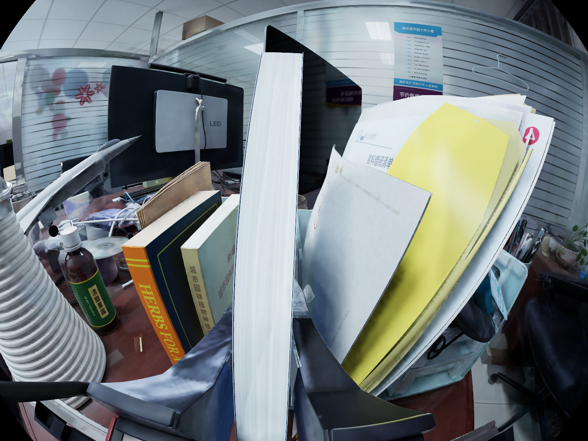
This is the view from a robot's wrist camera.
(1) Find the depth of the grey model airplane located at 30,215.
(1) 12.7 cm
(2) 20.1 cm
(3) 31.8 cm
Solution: (2)
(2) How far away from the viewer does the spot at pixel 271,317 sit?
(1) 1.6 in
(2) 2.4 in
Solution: (2)
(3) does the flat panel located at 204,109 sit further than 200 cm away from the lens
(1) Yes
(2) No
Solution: (2)
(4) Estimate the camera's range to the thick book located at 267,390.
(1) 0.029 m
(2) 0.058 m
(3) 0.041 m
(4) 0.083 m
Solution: (2)
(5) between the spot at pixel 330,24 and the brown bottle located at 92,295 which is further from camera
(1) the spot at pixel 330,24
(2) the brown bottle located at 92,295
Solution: (1)
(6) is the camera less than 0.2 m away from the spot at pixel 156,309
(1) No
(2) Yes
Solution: (2)
